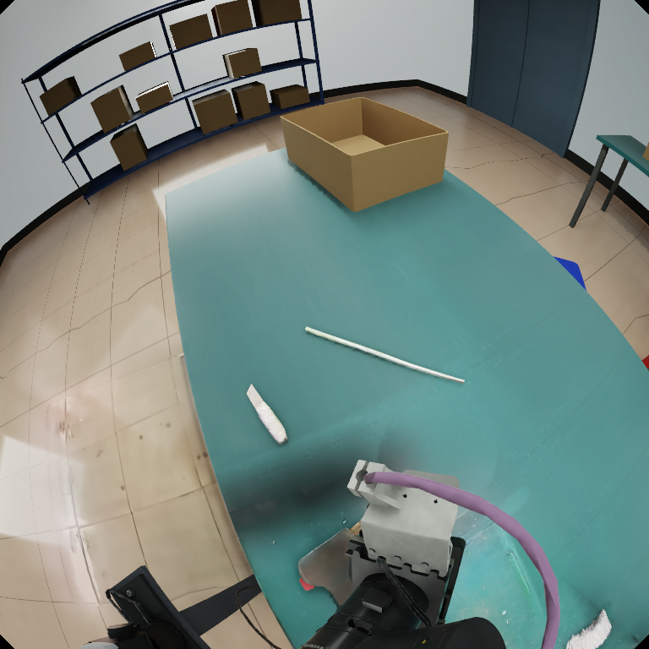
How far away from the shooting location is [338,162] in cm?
62.9

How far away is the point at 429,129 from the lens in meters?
0.677

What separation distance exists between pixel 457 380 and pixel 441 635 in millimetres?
402

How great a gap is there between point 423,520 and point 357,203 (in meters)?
0.659

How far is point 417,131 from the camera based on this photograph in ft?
2.369

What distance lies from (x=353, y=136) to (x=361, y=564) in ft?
3.732

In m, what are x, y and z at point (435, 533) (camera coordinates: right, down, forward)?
(0.063, 0.119, 0.140)

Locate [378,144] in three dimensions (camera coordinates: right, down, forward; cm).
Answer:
(17.7, -59.3, 89.4)

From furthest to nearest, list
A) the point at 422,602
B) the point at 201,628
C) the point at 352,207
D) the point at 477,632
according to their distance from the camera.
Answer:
the point at 352,207 > the point at 201,628 > the point at 422,602 > the point at 477,632

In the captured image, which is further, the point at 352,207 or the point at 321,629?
the point at 352,207

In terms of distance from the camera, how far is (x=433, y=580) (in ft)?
0.490

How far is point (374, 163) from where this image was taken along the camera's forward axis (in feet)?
2.000

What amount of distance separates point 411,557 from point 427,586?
0.106 ft

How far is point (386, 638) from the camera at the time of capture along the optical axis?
0.299 feet

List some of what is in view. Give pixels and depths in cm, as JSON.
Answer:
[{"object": "long white stick", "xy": [309, 329], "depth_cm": 51.8}, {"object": "knife", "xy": [261, 406], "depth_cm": 45.1}]

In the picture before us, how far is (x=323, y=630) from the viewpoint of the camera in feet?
0.407

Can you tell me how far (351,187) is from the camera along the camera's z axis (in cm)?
64.0

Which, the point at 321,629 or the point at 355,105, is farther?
the point at 355,105
